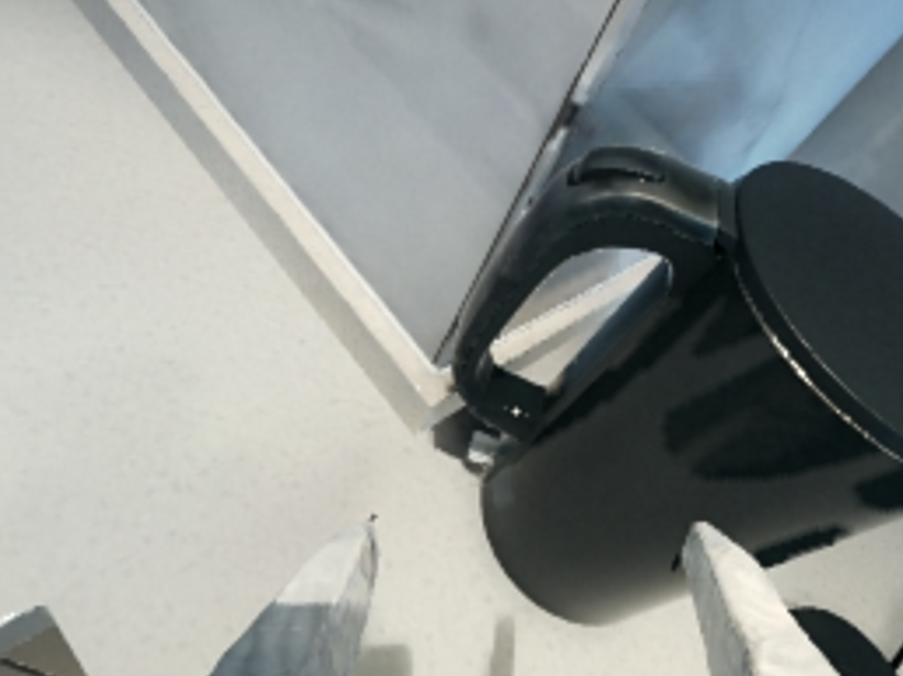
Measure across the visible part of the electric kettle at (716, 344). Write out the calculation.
Actual size ~ 15.0 cm
Edges: (645, 147), (794, 558)
Size in pixels = sqrt((794 - 645)**2 + (558 - 147)**2) = 437 px
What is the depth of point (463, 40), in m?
0.206
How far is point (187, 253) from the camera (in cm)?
33.5
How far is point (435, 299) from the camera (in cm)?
28.9
